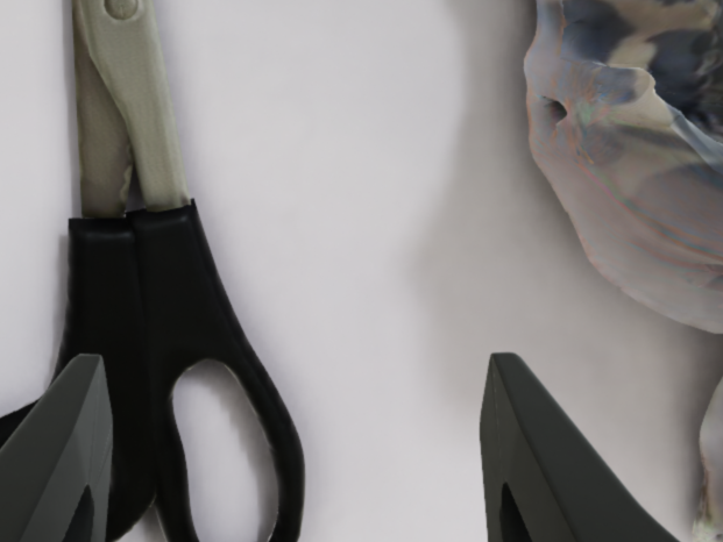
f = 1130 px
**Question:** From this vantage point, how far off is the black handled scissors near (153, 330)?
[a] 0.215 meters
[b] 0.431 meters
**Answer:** [a] 0.215 meters

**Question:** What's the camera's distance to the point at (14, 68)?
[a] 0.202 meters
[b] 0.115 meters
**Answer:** [a] 0.202 meters

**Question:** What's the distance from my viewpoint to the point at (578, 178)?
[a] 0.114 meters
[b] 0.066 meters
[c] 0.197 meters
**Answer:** [c] 0.197 meters

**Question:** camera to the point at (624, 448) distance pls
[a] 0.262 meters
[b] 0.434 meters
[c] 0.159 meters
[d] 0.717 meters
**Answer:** [a] 0.262 meters

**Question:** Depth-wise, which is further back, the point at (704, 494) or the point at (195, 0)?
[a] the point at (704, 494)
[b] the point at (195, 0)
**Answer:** [a] the point at (704, 494)

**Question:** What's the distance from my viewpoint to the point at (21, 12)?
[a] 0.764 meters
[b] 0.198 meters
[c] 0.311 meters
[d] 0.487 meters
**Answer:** [b] 0.198 meters

